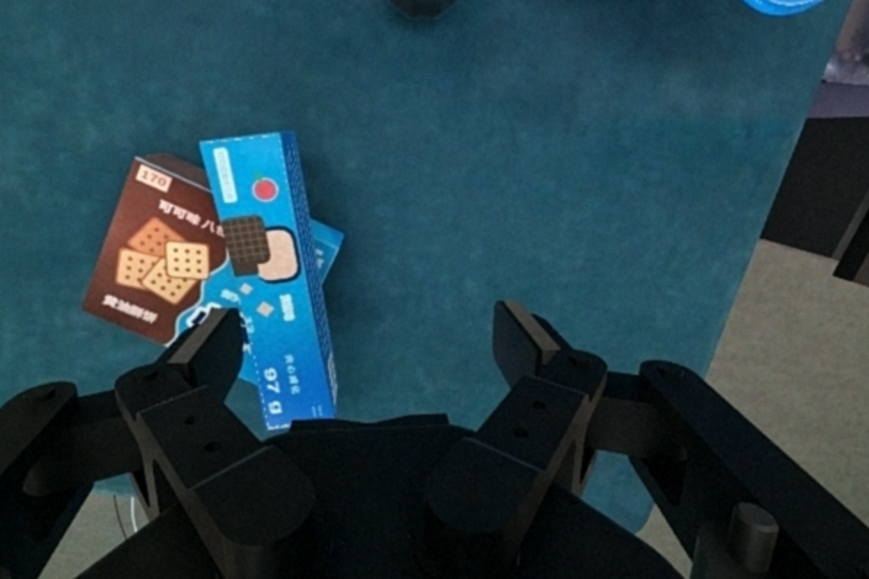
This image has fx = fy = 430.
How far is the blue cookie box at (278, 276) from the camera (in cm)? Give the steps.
Physical size ≈ 5.9 cm
Endpoints: (236, 285), (319, 269)
Size in the image = √((319 − 236)² + (285 − 269)²) = 85 px
Distance from the camera = focal length × physical size / size in the image = 430 × 5.9 / 85 = 29.8 cm
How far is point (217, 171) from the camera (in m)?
0.278
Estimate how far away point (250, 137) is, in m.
0.274
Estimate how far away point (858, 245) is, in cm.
40.5
